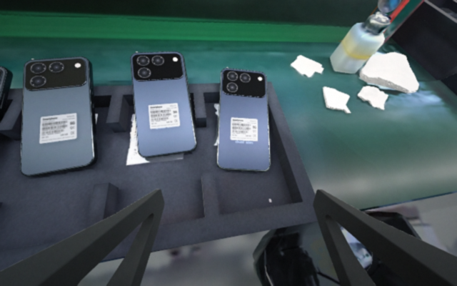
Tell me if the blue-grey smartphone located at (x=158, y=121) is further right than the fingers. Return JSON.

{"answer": false}

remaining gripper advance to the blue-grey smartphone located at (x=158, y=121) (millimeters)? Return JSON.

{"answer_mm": 137}

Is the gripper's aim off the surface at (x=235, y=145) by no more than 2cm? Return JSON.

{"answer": false}

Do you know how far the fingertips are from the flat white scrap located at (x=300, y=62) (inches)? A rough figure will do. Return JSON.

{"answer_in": 15}

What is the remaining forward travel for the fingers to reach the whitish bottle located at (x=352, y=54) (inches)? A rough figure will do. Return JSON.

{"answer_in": 12}

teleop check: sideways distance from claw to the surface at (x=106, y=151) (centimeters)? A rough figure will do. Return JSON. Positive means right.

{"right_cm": -17}

